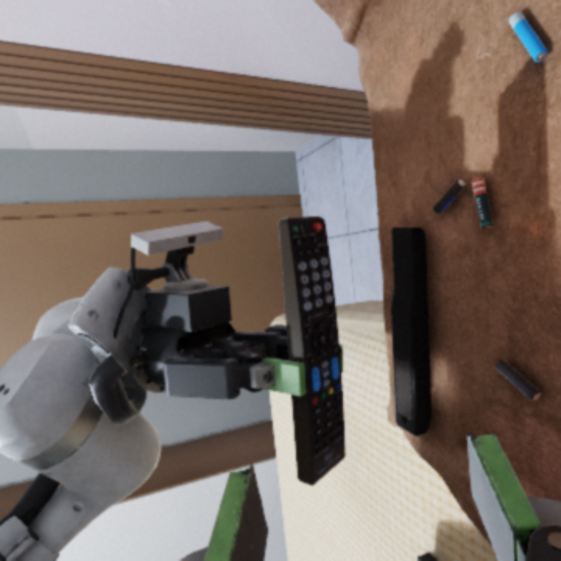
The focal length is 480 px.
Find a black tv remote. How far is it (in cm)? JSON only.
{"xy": [413, 262], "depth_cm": 50.3}
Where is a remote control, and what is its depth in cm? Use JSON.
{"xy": [323, 443], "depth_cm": 36.8}
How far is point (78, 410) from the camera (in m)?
0.44
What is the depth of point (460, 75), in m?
0.44
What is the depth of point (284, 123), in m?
1.60
